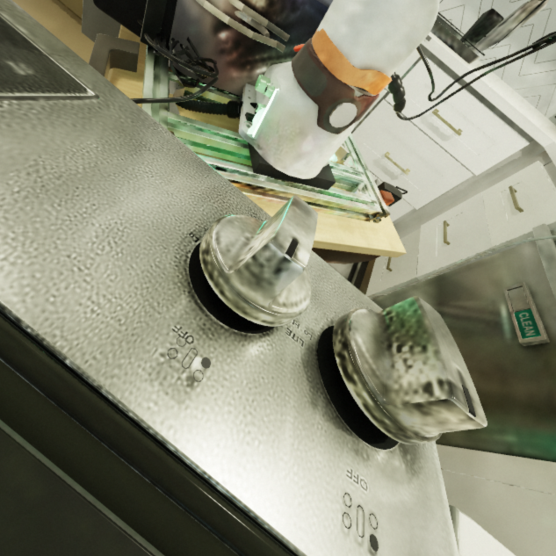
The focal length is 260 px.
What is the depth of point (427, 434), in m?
0.09
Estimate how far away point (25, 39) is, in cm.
14.9
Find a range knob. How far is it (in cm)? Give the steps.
Location: (416, 366)
Edge pixels: (350, 393), (460, 352)
Span in the image = √((460 − 350)² + (393 − 352)²) = 117 px
Actual span ≈ 4.2 cm
Depth = focal length × actual span ÷ span in the image = 260 × 4.2 ÷ 117 = 9.3 cm
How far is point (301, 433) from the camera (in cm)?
8.7
